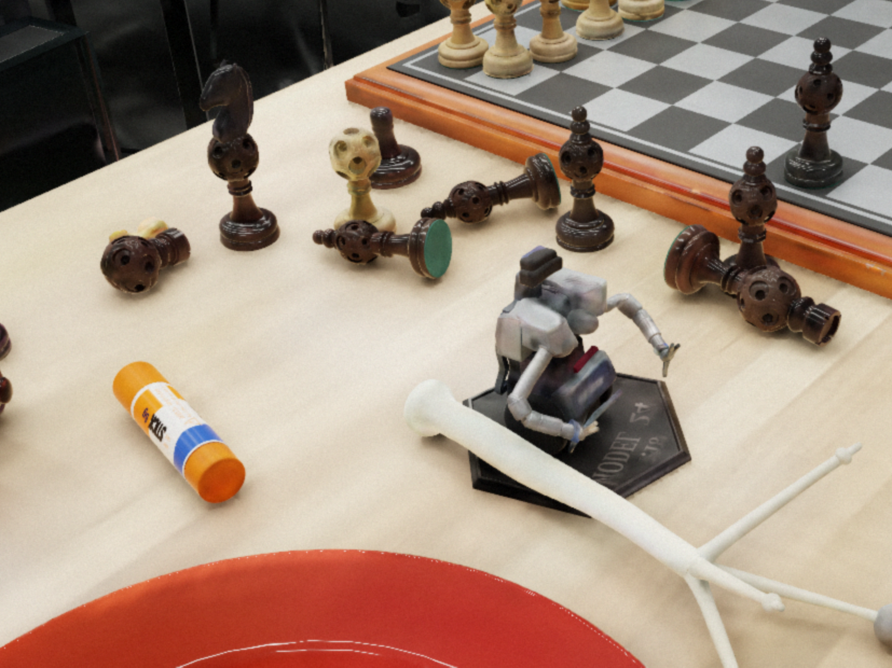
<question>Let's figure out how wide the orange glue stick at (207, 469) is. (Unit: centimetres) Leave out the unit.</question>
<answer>2.0</answer>
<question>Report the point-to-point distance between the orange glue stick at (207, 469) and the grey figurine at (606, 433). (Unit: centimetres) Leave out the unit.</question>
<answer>14.9</answer>
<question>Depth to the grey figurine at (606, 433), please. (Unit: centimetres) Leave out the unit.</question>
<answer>49.1</answer>
